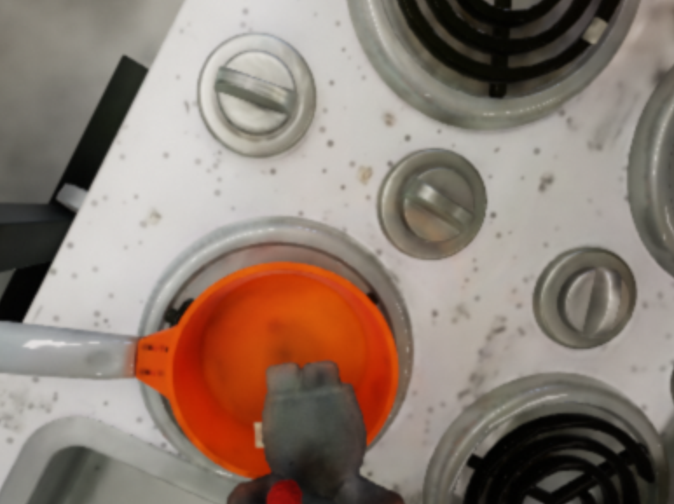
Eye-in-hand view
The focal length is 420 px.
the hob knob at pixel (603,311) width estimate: 4 centimetres.
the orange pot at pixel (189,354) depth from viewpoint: 17 centimetres.
